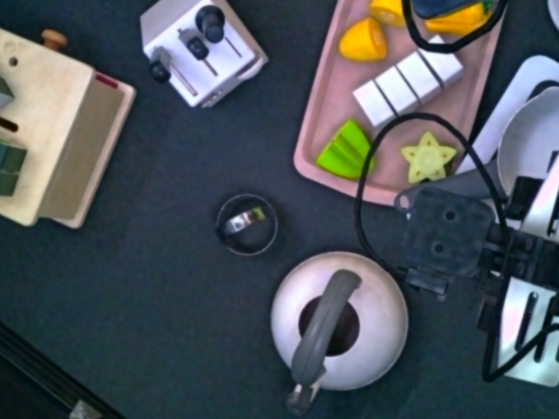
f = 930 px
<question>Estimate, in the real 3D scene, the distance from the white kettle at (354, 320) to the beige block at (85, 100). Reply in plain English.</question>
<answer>I get 31.1 cm.</answer>
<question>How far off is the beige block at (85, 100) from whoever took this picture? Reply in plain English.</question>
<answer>Roughly 80.3 cm.</answer>
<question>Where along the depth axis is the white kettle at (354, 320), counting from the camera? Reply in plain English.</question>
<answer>It's about 84.8 cm away.</answer>
